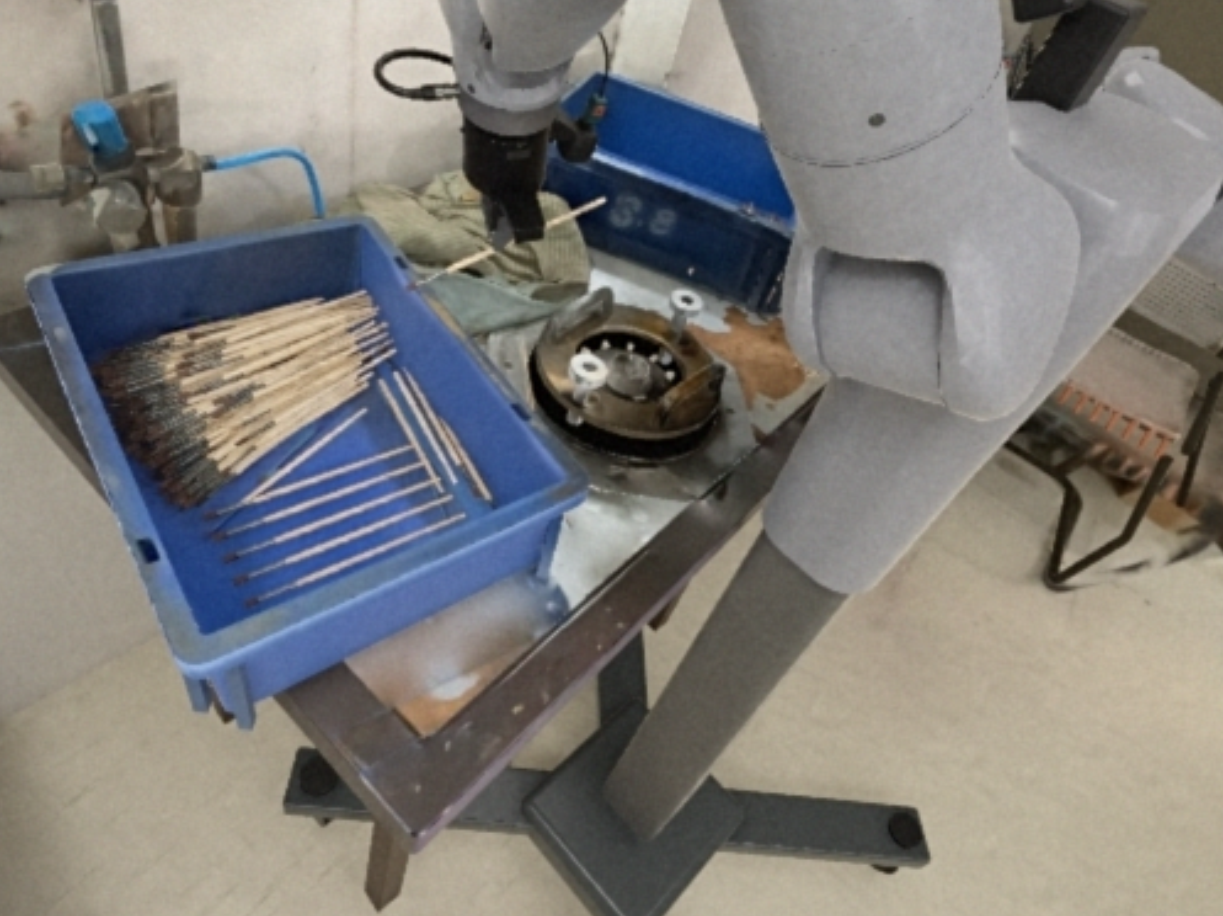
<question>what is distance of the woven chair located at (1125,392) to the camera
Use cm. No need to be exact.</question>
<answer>188 cm</answer>
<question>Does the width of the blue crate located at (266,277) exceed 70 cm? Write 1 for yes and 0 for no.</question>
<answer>0</answer>
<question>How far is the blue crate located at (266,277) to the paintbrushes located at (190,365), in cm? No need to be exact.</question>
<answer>11 cm</answer>
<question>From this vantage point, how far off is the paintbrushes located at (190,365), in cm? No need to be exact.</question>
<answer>78 cm</answer>
